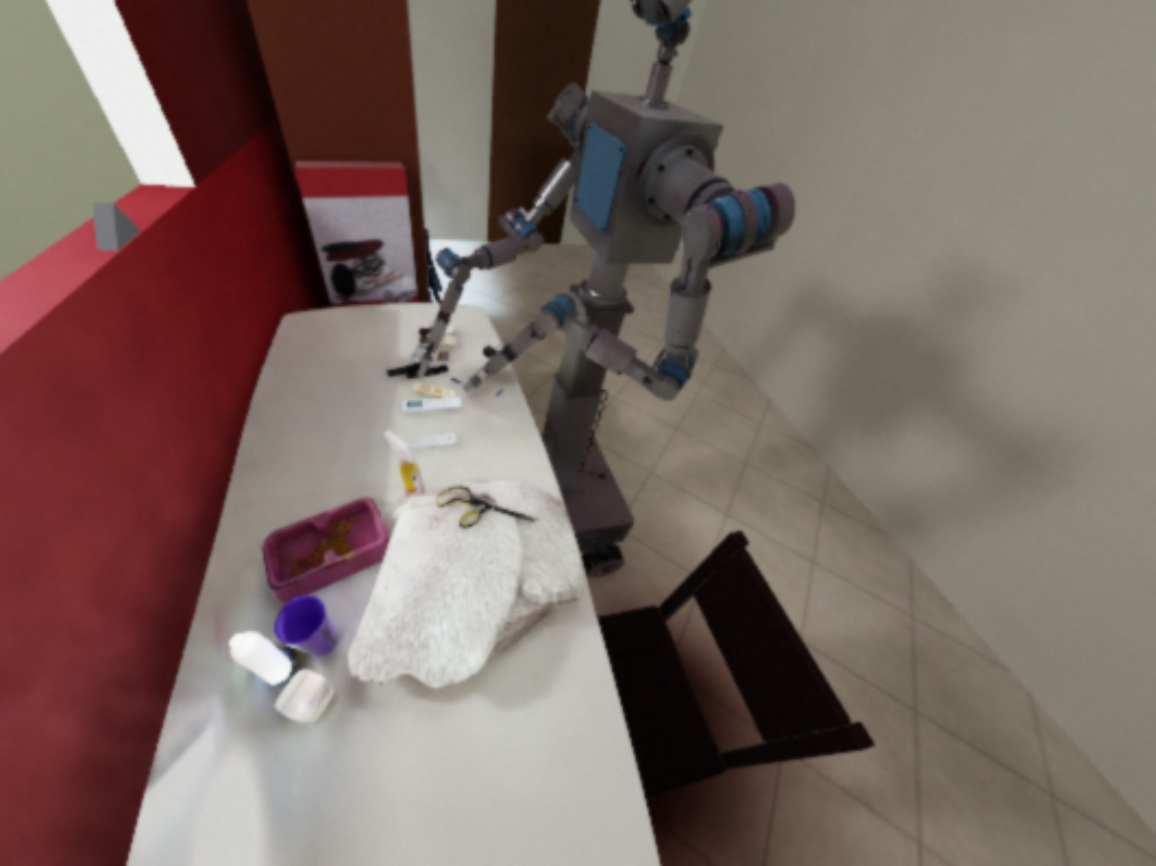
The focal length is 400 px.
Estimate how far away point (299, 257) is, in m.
1.866
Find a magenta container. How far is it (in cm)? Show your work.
Position in the image: (373, 538)
Endpoints: (311, 515), (337, 580)
Apparent size = √((337 − 311)² + (580 − 515)²) = 70 px
Real size ≈ 17.0 cm
Distance from the camera = focal length × real size / apparent size = 400 × 17.0 / 70 = 97.1 cm
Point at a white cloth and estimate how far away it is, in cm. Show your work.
Position in the image: (443, 608)
Endpoints: (376, 577), (504, 620)
Apparent size = √((504 − 376)² + (620 − 577)²) = 135 px
Real size ≈ 29.0 cm
Distance from the camera = focal length × real size / apparent size = 400 × 29.0 / 135 = 85.9 cm
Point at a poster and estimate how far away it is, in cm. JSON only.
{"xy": [377, 255], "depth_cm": 177.8}
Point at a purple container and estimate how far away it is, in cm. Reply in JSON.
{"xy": [308, 621], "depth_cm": 83.9}
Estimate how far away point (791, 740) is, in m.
0.846
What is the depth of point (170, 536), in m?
0.949
